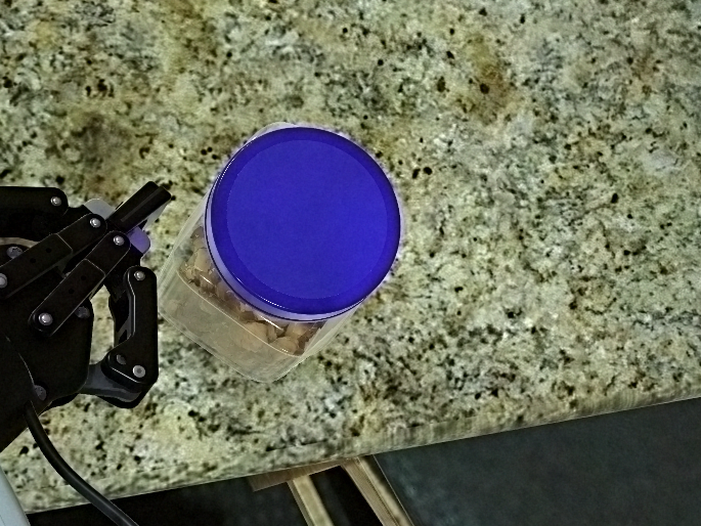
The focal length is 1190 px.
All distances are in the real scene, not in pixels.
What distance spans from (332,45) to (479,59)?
0.399ft

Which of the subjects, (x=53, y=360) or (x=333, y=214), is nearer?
(x=53, y=360)

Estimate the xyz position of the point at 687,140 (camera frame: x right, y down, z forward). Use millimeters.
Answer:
(282, -102, 984)

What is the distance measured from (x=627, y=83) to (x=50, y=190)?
58.3cm

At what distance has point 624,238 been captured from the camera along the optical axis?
94.8cm

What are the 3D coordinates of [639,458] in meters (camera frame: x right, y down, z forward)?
(0.305, 0.207, 1.256)

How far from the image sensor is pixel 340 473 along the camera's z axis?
6.024 feet

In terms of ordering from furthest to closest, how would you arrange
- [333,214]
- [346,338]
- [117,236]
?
[346,338], [333,214], [117,236]

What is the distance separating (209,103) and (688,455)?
0.69 m

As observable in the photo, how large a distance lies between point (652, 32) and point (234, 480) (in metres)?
1.04

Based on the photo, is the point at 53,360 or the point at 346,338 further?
the point at 346,338

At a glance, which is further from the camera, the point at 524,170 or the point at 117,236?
the point at 524,170

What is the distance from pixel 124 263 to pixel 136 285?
0.01 m

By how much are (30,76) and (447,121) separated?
313mm

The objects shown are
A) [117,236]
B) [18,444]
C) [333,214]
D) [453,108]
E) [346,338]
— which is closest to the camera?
[117,236]

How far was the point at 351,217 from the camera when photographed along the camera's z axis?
0.70 metres

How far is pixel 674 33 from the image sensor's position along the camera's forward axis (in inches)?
39.61

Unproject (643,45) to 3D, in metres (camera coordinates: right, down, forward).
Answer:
(0.247, -0.184, 0.995)

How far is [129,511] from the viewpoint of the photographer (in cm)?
174.5

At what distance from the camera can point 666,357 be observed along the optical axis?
0.93 meters

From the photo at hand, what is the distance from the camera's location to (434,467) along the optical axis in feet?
4.00

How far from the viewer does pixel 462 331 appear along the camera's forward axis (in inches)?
35.17

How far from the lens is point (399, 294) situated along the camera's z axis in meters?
0.89
